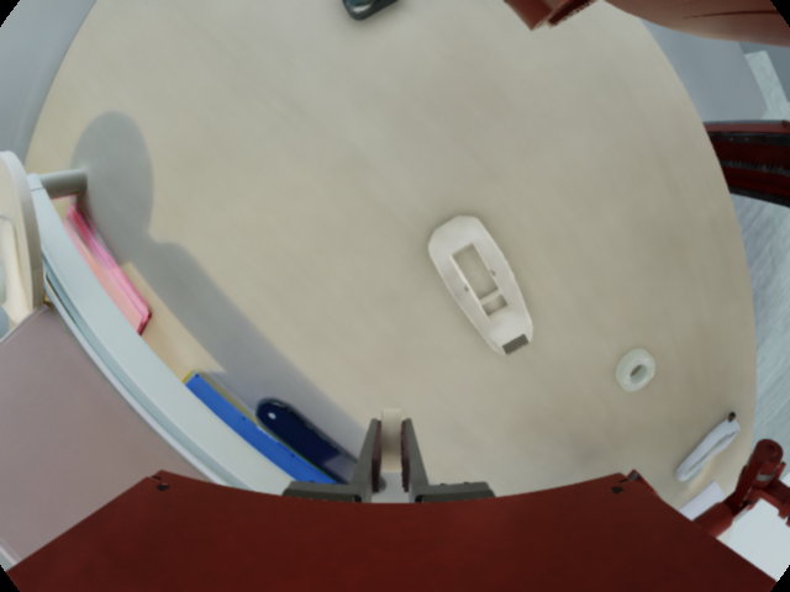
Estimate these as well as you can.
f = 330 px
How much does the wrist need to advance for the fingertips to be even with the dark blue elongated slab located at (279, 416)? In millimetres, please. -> Looks like 181 mm.
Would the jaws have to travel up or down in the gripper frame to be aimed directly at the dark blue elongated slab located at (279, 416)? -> In the end effector's frame, the vertical direction toward the dark blue elongated slab located at (279, 416) is down.
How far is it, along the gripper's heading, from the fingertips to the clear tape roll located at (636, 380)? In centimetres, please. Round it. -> Estimated 11 cm.
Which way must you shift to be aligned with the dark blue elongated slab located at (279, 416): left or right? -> I'm going with left.
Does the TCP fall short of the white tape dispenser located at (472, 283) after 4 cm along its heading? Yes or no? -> yes
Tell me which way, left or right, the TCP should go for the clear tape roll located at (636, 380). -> It's right for the clear tape roll located at (636, 380).
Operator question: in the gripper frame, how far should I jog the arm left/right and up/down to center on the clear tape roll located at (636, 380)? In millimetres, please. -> Aligning the claw with the clear tape roll located at (636, 380) in the gripper's frame takes 282 mm right and 10 mm down.
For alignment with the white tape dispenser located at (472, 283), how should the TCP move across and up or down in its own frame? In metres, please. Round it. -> The sideways and vertical offset from the gripper's axis to the white tape dispenser located at (472, 283) is 0.07 m right and 0.10 m up.
